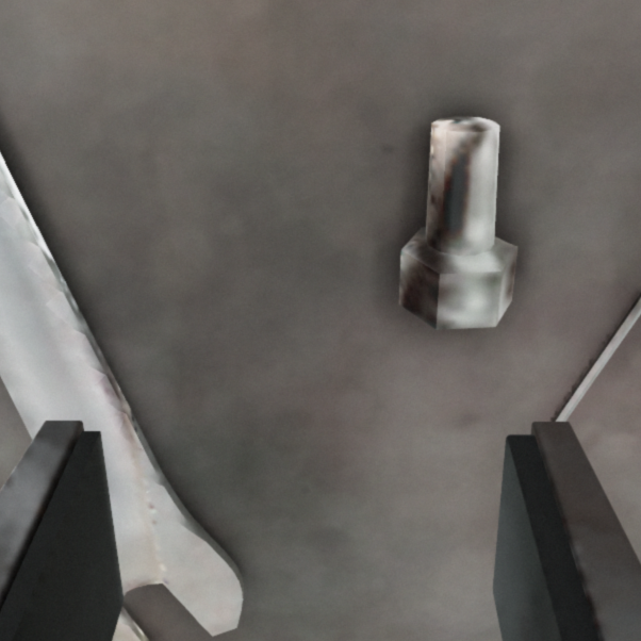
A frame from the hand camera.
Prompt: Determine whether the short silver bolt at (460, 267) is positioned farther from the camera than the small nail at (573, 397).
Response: nope

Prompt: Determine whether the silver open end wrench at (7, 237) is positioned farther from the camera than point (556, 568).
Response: yep

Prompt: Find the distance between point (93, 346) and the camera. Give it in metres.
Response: Looks like 0.150 metres.

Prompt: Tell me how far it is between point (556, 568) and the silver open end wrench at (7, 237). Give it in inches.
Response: Best guess: 3.7 inches.

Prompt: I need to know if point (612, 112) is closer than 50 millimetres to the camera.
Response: nope

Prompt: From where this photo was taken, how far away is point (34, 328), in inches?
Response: About 5.8 inches.

